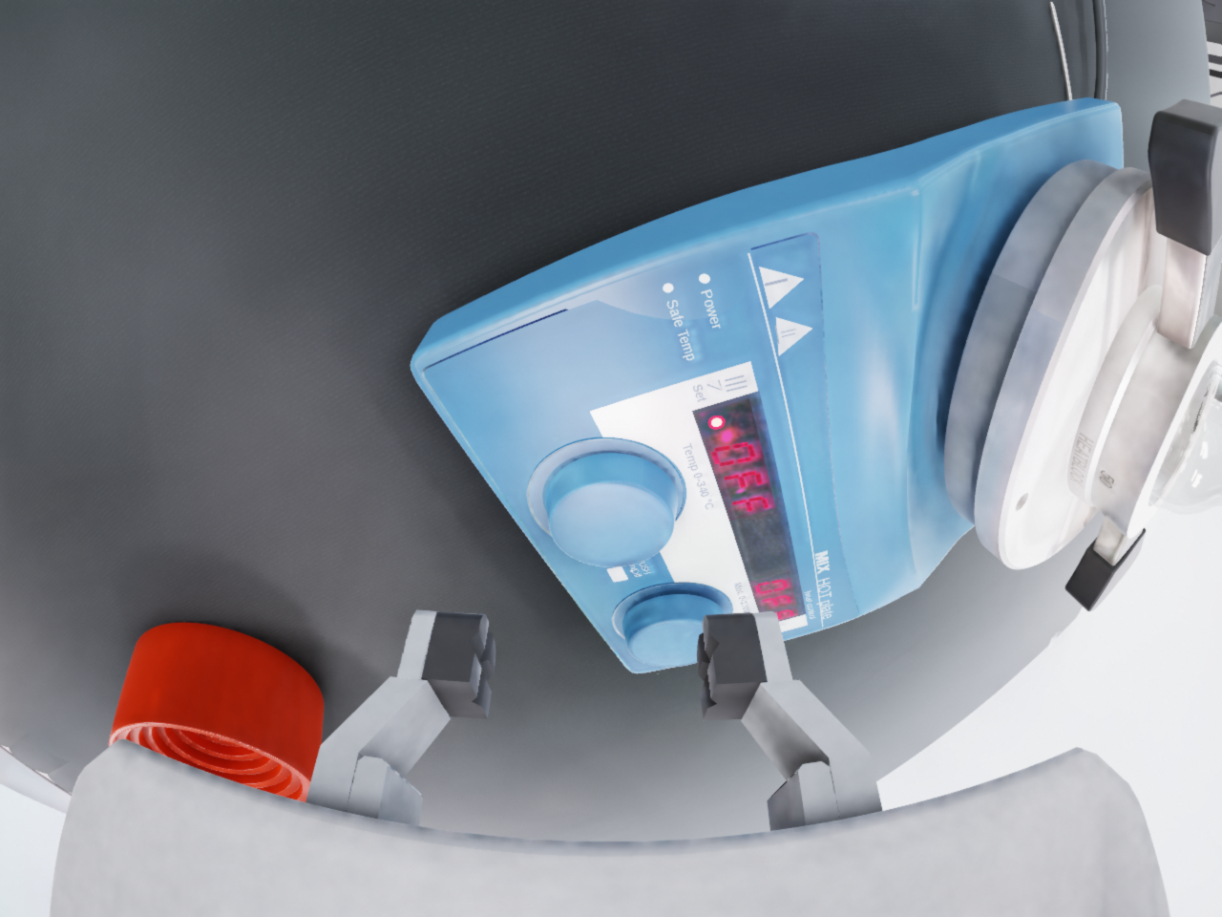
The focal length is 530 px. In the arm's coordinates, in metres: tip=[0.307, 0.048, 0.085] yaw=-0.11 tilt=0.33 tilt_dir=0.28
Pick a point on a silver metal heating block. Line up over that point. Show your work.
Silver metal heating block: pixel (1054, 466)
Where the gripper would land: (559, 529)
Error right in the picture ~ 0.130 m
Error up in the picture ~ 0.023 m
Picture right, in the arm's axes = (cos(yaw), sin(yaw)) = (cos(-0.11), sin(-0.11)) = (0.994, -0.110)
Picture up, in the arm's axes = (-sin(yaw), cos(yaw)) = (0.110, 0.994)
Move = error right * picture right + error up * picture up = 0.130 * (0.994, -0.110) + 0.023 * (0.110, 0.994) = (0.132, 0.009) m
Target = tip + move = (0.307, 0.048) + (0.132, 0.009) = (0.439, 0.057) m
Length of the move = sqrt(0.132**2 + 0.009**2) = 0.132 m
Lined up already (within 0.02 m)? 0.132 >= 0.02, so no
